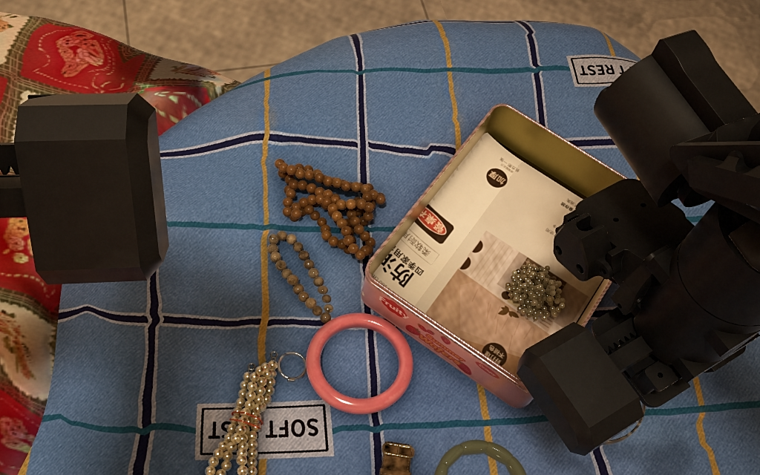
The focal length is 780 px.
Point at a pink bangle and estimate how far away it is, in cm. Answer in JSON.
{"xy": [317, 342], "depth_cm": 57.9}
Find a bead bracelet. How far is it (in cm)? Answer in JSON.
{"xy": [302, 257], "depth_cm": 61.3}
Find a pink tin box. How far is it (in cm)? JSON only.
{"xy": [511, 125], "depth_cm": 66.4}
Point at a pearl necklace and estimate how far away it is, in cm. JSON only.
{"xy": [254, 411], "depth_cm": 54.7}
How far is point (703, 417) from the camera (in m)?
0.584
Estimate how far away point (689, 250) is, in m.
0.373
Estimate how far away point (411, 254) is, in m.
0.624
